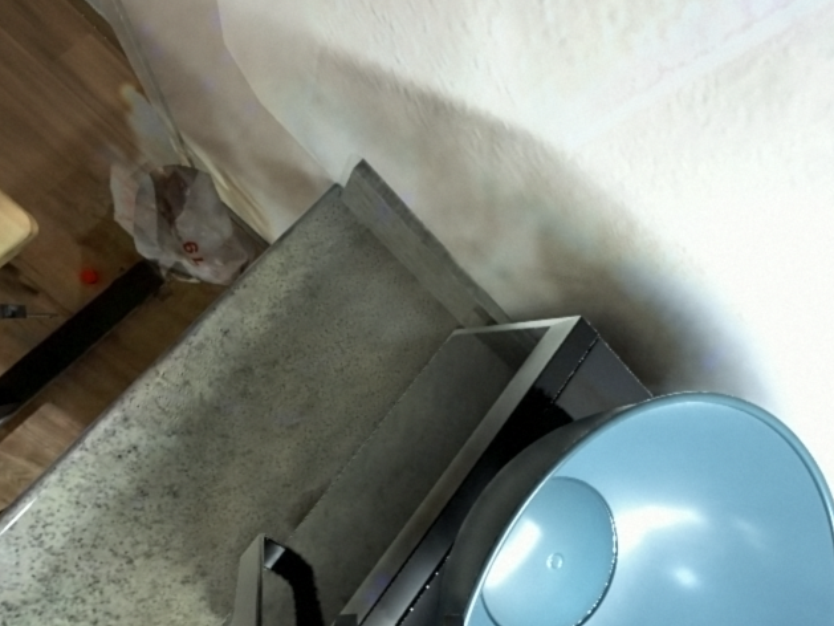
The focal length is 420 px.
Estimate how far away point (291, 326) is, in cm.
53.1
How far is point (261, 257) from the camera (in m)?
0.521
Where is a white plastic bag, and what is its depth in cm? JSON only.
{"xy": [198, 222], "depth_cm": 98.5}
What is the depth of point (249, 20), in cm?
39.2
